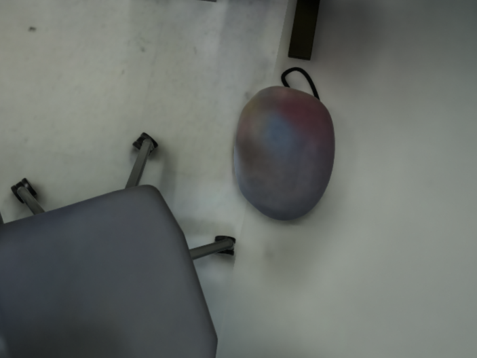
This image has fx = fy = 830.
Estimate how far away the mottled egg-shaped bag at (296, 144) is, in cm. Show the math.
Actual size ≈ 29.6 cm
Endpoints: (234, 144), (335, 144)
Apparent size = 335 - 234 = 101 px
Depth = focal length * actual size / apparent size = 830 * 29.6 / 101 = 243.2 cm
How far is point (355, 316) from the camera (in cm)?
242.0
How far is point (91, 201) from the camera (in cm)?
209.0
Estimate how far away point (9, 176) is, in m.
2.505
